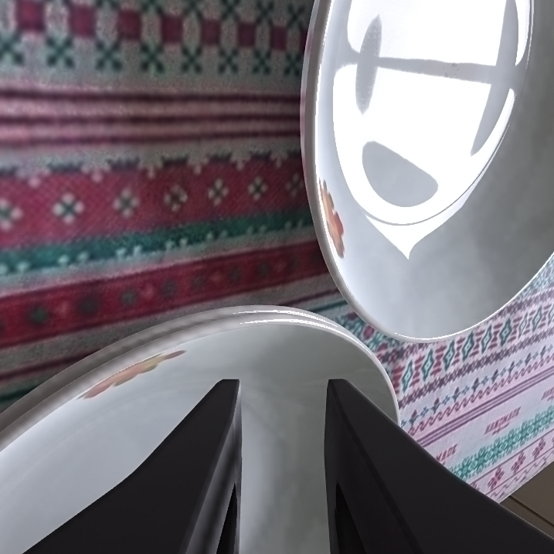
Along the camera's viewing axis, pixel [63, 467] is 154 mm out.
The direct distance between pixel [349, 492] and pixel [42, 491] works out to 116 mm.
Between pixel [341, 32] and pixel [63, 467], the distance is 141 mm.
The estimated distance from pixel [245, 346] to pixel [525, 58] is 166 mm.
The camera is separated from pixel [42, 491] by 152 mm.
Behind pixel [341, 32], at a greater camera distance, sits pixel [525, 58], by 65 mm.
